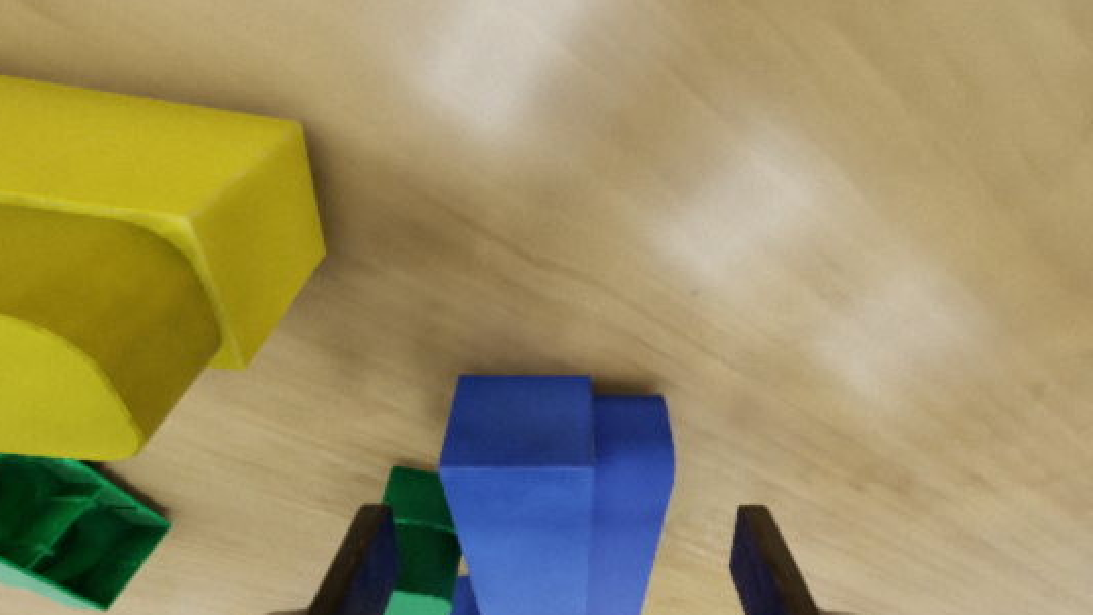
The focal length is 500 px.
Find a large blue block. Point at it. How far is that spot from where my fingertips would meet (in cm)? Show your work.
Where the fingertips would meet: at (566, 507), depth ≈ 14.0 cm
Large blue block: at (554, 552), depth ≈ 14.8 cm
Forward = object depth − fingertip depth = 14.8 − 14.0 = 0.8 cm
Right of the fingertips ≈ -0.4 cm
Down from the fingertips ≈ 1.8 cm
Distance = √(forward² + right² + down²) = √(0.8² + (-0.4)² + 1.8²) = 2.0 cm
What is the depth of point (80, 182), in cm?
7.1
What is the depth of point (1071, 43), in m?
0.089
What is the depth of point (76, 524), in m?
0.192
